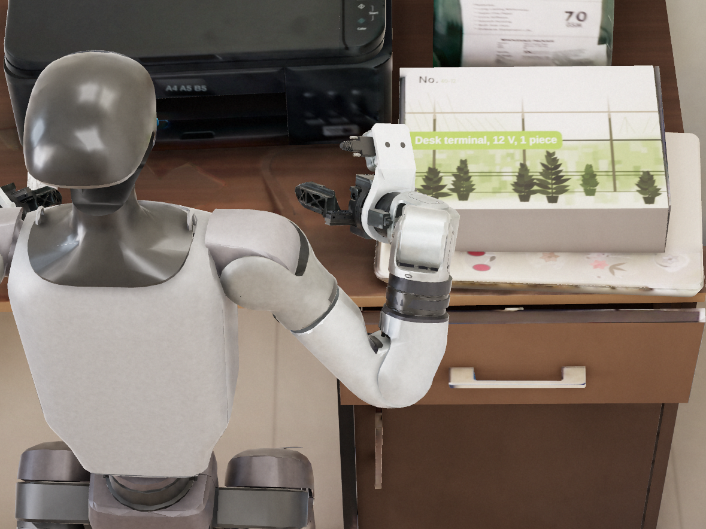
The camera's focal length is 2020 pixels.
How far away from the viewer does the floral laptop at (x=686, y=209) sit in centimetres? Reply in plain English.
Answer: Looks like 232 centimetres.
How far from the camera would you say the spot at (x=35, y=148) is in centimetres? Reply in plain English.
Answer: 175 centimetres.
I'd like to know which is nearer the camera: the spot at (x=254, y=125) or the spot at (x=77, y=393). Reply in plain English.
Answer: The closer one is the spot at (x=77, y=393).
